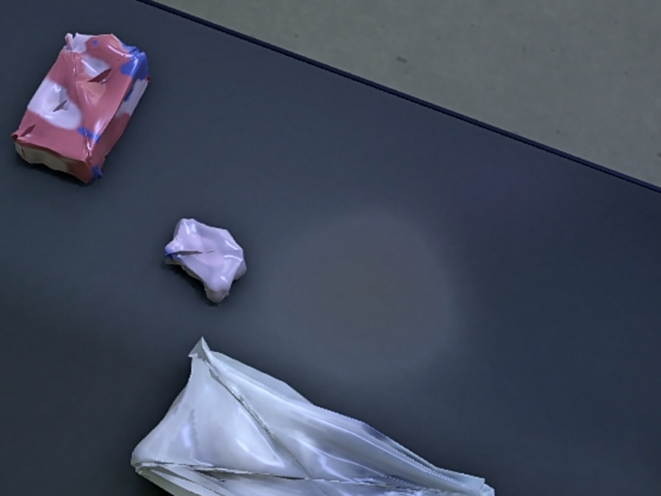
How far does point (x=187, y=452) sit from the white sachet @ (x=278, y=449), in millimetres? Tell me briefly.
Looks like 33 millimeters.
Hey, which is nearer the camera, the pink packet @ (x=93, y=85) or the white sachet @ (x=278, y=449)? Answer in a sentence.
The white sachet is closest.
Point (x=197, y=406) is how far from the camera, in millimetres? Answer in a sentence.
I'd estimate 246 millimeters.
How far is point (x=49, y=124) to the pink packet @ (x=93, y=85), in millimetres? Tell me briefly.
roughly 25 millimeters
